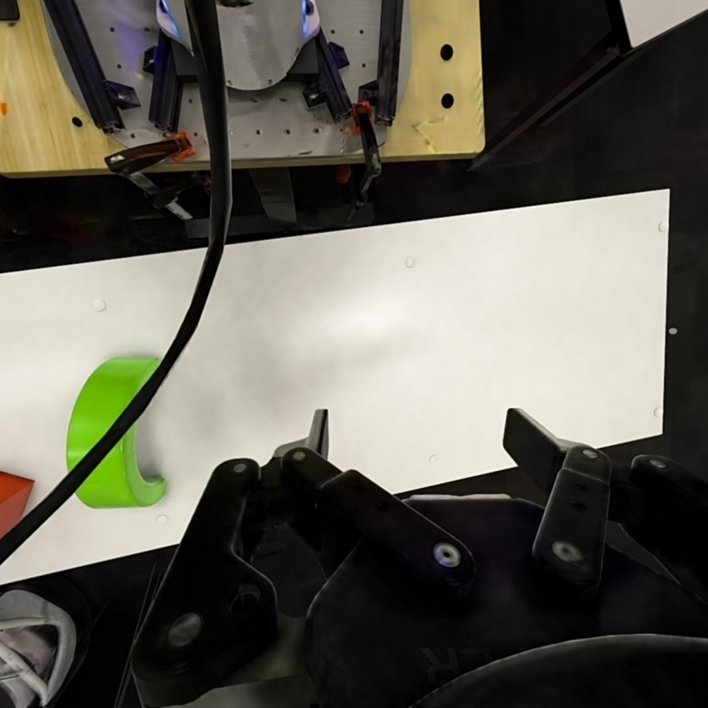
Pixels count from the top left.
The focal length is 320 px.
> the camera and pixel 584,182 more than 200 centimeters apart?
nope
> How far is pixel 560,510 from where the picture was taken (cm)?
7.9 centimeters.
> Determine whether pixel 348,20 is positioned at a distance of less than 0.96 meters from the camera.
yep
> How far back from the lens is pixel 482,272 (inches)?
Approximately 13.6 inches.
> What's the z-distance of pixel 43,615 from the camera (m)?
Maybe 1.004 meters.
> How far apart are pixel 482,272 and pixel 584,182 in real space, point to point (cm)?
Estimated: 138.8 centimeters.
